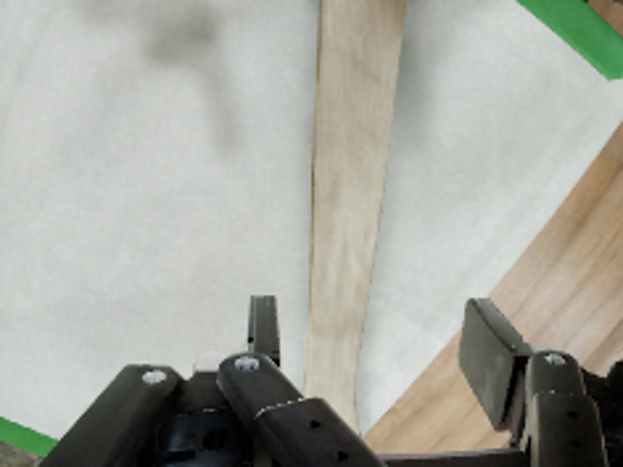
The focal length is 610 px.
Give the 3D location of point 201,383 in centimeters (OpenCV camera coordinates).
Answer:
(-2.2, 3.1, 12.2)

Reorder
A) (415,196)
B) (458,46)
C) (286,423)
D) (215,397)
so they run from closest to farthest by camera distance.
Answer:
(286,423) < (215,397) < (458,46) < (415,196)

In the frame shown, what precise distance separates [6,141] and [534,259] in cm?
127.6

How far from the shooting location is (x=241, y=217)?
0.201m

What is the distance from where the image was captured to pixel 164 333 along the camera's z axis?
220 millimetres

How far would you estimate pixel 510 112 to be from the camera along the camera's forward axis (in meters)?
0.195

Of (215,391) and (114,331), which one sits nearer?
(215,391)

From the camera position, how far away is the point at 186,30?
0.169 m

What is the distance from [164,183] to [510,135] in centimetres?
11.7

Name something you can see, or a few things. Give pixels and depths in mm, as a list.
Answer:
- wooden slotted spatula (349, 104): 179 mm

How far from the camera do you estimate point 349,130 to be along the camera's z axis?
184mm

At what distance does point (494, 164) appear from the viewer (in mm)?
203

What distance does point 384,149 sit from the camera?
18.8 cm

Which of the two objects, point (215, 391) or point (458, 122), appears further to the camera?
point (458, 122)

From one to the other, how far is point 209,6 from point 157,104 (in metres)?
0.034

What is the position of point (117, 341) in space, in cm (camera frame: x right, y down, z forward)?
(-7.3, 4.1, 21.9)

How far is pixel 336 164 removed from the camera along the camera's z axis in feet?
0.620

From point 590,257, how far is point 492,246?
1.246m
